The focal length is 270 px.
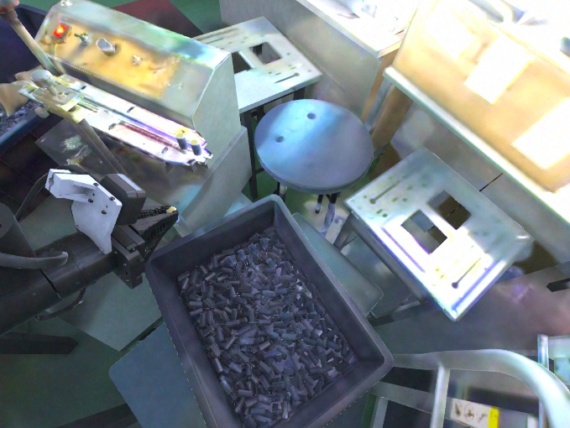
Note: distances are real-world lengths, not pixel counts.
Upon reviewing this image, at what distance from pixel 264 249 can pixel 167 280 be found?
0.23 m

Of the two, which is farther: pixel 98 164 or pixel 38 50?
pixel 98 164

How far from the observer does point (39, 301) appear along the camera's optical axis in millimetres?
251

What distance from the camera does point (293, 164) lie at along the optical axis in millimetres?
713

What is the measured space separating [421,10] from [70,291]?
81.8 centimetres

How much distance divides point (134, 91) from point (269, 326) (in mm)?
528

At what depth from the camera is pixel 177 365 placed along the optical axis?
556 millimetres

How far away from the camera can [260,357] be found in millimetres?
562

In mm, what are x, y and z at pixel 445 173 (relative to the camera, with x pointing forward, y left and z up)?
(729, -439, 109)

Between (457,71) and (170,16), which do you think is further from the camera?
(170,16)

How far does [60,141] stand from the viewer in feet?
1.91

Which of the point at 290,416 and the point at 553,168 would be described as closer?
the point at 290,416

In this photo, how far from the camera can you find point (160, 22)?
1.24 metres

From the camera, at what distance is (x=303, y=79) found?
865mm

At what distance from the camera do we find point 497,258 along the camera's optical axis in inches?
24.39

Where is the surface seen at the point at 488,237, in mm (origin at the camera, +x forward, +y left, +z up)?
(644, -496, -58)

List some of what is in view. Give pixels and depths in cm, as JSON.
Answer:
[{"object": "rectangular stool", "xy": [440, 270], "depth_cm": 60.1}, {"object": "round stool", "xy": [300, 144], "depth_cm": 75.2}, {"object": "grey cart", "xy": [557, 404], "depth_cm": 29.5}]

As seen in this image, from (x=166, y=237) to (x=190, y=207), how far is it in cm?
13.3
